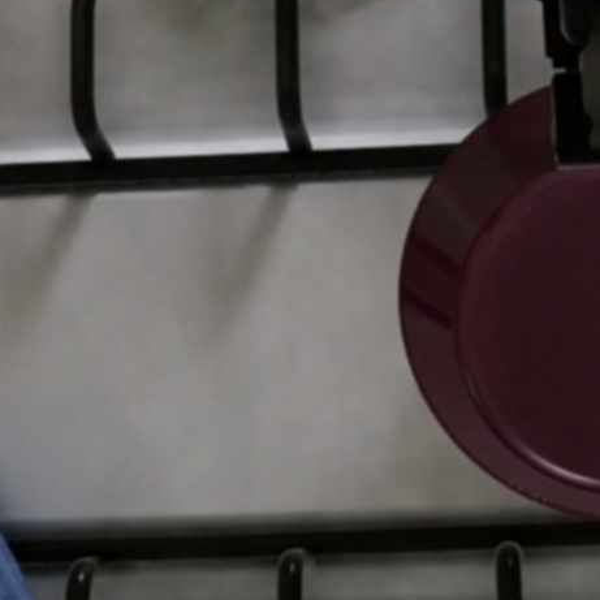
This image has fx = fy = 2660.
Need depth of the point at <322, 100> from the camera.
31.1 in
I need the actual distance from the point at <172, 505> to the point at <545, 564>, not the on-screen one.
4.1 in
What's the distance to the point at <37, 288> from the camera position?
30.0 in
